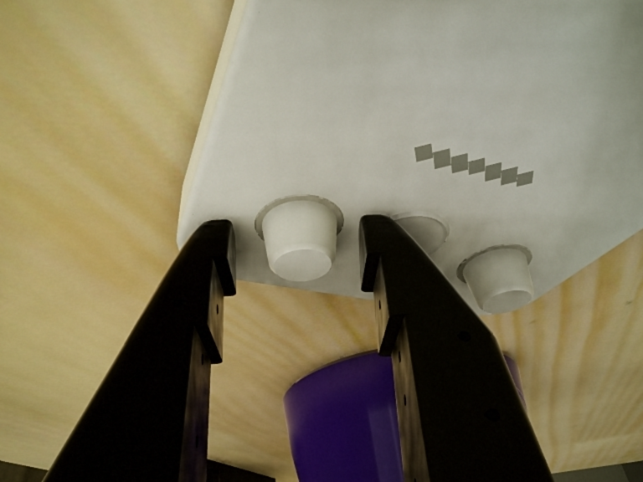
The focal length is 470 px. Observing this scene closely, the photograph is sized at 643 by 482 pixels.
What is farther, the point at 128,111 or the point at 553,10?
the point at 128,111

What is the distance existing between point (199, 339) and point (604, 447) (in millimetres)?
371

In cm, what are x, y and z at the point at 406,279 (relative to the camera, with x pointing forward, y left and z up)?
(6.6, -1.2, -0.5)

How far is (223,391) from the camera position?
0.585 feet

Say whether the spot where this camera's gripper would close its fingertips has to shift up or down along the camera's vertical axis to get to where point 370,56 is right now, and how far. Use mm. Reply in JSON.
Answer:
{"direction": "up", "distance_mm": 20}

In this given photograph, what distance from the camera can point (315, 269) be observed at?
0.074 metres

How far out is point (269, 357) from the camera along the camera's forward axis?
0.514 ft

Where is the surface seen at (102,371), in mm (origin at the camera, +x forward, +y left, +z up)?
(154, 71, -42)

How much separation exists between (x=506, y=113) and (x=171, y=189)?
5.9 cm

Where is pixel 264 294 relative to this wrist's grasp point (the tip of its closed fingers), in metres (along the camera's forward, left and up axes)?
(0.046, 0.014, -0.015)

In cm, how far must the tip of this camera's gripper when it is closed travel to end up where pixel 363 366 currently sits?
8.9

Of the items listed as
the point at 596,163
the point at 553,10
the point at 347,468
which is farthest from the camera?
the point at 347,468

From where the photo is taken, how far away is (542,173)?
7.3 cm

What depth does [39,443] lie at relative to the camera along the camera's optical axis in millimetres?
213

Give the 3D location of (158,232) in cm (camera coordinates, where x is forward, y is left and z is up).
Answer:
(9.9, 3.4, 0.2)

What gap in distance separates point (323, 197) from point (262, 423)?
17.2 cm

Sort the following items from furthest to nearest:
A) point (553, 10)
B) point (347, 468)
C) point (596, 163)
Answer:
1. point (347, 468)
2. point (596, 163)
3. point (553, 10)

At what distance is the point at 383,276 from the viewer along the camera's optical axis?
6.7 cm

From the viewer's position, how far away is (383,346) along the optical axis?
7.0 centimetres

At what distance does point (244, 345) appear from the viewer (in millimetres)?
147

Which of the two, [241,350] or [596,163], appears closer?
[596,163]

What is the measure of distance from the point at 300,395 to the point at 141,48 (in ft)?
0.431

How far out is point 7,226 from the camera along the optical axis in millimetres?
93

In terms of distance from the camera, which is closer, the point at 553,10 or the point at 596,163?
the point at 553,10

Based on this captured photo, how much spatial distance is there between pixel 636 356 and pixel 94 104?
0.207 metres

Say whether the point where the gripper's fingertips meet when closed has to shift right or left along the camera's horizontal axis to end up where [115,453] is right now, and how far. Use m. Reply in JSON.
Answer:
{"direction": "left", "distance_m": 0.021}

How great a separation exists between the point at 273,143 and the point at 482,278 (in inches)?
1.91
